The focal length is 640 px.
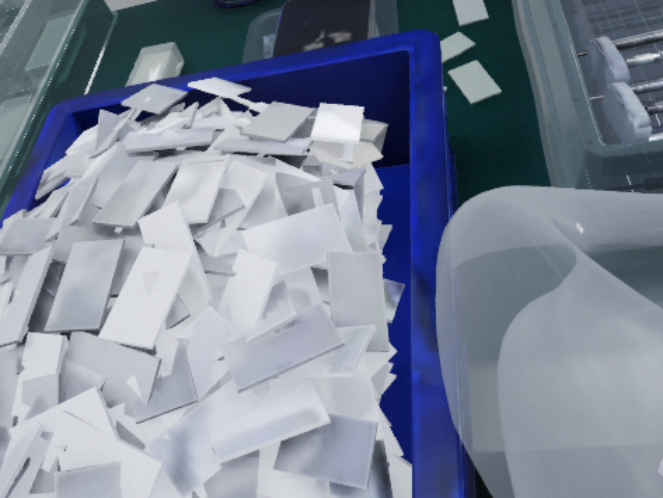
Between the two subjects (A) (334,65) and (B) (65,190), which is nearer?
(B) (65,190)

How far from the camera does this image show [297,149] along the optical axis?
255 millimetres

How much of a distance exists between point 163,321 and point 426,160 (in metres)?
0.127

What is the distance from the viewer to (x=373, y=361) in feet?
0.752

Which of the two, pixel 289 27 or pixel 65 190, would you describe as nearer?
pixel 65 190

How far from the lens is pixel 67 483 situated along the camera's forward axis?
18.9 cm

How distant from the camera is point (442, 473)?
0.189 m

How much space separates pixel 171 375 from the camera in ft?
0.674

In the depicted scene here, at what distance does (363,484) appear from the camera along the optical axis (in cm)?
19.7

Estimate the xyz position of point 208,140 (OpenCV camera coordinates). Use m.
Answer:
(-0.054, -0.047, 0.273)

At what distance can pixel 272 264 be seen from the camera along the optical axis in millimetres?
217

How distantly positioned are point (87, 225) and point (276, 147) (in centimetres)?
8.1

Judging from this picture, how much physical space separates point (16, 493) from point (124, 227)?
98 millimetres

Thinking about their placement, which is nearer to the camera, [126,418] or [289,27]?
[126,418]

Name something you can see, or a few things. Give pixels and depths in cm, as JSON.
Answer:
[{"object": "t-shaped component", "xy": [632, 115], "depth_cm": 30.2}]

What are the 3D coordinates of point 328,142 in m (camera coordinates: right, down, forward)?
(-0.001, -0.047, 0.278)

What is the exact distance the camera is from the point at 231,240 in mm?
239

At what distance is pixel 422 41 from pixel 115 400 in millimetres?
221
